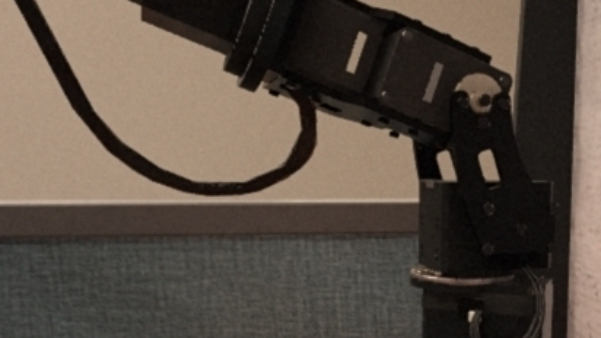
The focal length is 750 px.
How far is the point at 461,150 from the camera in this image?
26.5cm

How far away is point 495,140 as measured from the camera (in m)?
0.267

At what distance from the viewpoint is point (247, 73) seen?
26.0 centimetres

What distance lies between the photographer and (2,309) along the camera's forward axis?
47.9 centimetres

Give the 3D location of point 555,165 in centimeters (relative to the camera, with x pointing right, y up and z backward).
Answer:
(14.4, 0.3, -41.4)

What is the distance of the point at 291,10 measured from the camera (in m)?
0.261

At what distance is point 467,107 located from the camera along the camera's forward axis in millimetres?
265

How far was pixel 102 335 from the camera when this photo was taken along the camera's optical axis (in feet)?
1.574

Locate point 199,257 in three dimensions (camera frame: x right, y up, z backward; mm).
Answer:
(-61, -55, -479)

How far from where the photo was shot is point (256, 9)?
0.252 metres

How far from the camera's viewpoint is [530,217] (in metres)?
0.270
